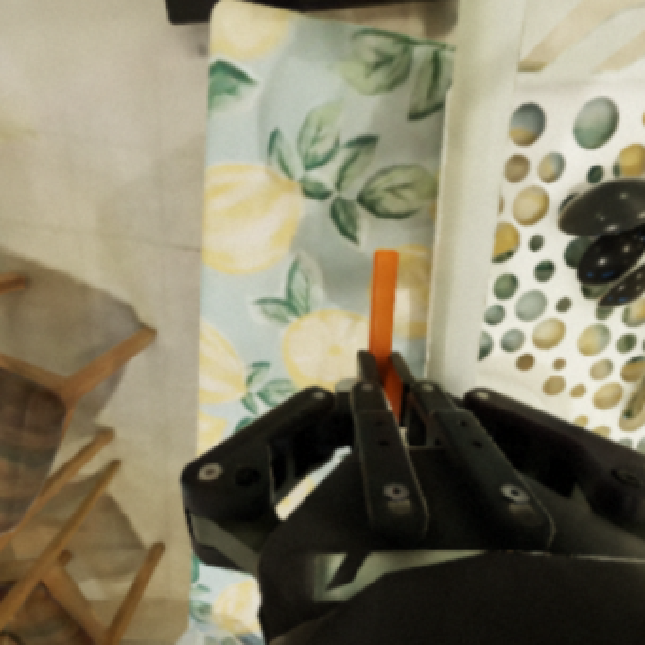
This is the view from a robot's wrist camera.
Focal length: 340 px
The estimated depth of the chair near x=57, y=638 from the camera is 0.842 m.
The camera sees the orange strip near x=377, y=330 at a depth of 0.159 m.
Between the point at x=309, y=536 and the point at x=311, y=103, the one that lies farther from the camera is the point at x=311, y=103.
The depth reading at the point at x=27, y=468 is 0.655 m.
